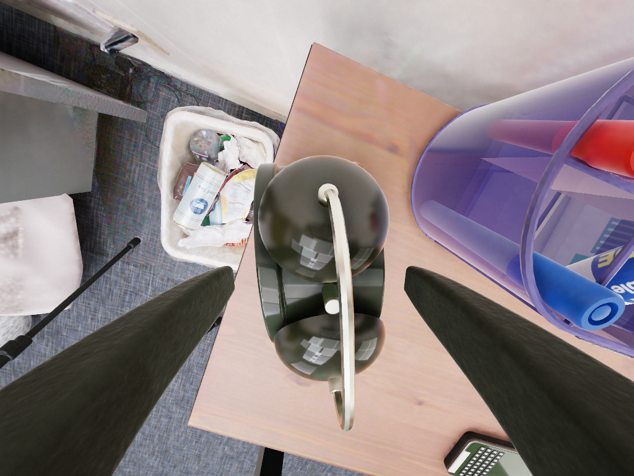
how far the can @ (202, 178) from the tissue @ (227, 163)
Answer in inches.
Approximately 2.8 inches.
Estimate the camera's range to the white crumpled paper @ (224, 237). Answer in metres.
Approximately 0.599 metres.
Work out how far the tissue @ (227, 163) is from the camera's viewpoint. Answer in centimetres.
Approximately 54.8 centimetres.
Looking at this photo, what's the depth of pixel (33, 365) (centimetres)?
Approximately 116.6 centimetres.
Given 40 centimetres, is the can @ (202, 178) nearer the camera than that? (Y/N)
N.
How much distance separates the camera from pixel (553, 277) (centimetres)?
Approximately 8.7 centimetres.
